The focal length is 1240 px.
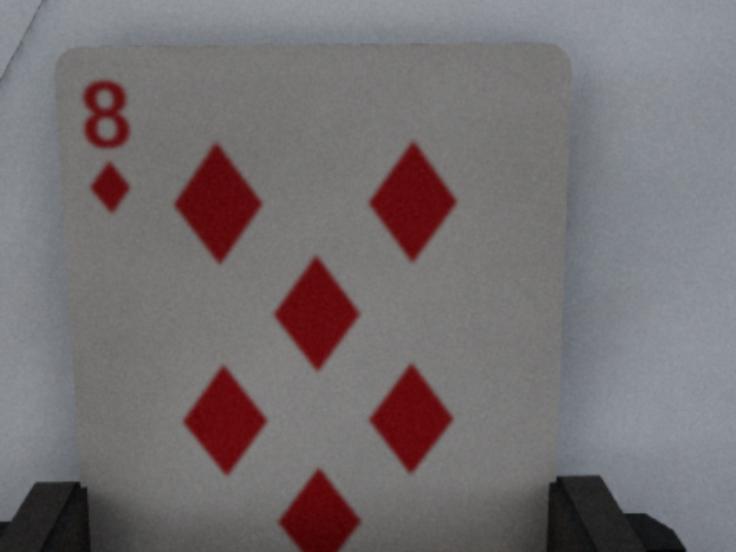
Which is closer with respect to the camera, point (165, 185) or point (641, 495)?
point (165, 185)

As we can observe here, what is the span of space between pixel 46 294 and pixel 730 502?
0.103 meters

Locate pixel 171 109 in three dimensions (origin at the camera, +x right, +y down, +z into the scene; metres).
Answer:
(-0.022, -0.018, 0.137)

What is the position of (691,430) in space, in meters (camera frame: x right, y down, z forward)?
(0.047, 0.022, 0.179)

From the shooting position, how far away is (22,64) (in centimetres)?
16.6

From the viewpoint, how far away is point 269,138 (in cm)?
13.8

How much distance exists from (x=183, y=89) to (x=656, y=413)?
0.277 feet

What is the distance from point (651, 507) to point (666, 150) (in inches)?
2.06

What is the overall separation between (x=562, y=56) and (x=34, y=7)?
7.2 centimetres

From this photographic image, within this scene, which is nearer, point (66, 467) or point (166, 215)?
point (166, 215)

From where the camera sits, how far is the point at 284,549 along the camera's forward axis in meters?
0.150

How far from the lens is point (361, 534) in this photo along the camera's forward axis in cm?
15.0

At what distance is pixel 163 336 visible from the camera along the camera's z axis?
0.143m

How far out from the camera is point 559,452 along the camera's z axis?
0.179 metres

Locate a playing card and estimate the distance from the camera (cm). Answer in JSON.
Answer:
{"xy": [300, 349], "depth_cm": 14.4}

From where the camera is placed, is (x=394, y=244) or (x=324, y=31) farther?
(x=324, y=31)

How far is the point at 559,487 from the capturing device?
147 millimetres

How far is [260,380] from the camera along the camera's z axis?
0.145m
